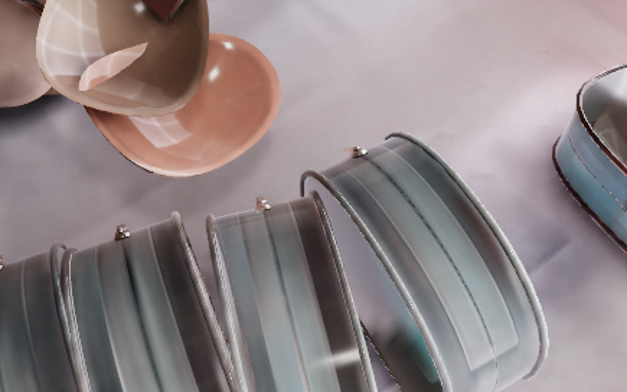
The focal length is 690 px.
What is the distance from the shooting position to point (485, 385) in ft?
1.113

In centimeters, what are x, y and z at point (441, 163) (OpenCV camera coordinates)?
(6.8, -1.7, 36.0)

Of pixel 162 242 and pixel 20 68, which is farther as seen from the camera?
pixel 20 68

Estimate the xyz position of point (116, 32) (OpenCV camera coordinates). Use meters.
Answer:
(-0.123, -0.102, 0.440)

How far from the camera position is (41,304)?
0.328 metres

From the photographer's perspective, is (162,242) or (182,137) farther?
(182,137)

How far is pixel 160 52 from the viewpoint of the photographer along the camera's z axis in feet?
1.448

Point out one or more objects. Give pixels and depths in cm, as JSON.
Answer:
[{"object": "clear case", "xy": [391, 245], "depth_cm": 33.4}]

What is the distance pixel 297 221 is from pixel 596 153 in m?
0.212

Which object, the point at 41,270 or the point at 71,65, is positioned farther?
the point at 71,65

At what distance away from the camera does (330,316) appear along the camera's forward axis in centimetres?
31.6

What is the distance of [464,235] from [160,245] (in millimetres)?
152

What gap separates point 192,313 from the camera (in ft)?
1.048

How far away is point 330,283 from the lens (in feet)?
1.065

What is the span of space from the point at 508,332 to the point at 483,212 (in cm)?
6.0

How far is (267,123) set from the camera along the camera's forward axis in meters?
0.449

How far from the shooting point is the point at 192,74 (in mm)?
425
